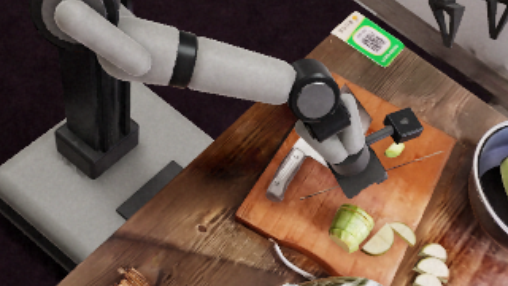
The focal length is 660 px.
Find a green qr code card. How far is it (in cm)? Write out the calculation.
Location: (357, 24)
Endpoints: (342, 21), (396, 57)
Size in pixels = √((396 − 342)² + (57 − 21)²) = 65 px
Physical size ≈ 12.6 cm
Depth = focal length × physical size / size in pixels = 660 × 12.6 / 65 = 127.9 cm
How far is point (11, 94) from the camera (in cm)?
187.9
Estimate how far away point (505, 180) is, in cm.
112.3
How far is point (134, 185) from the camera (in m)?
1.605
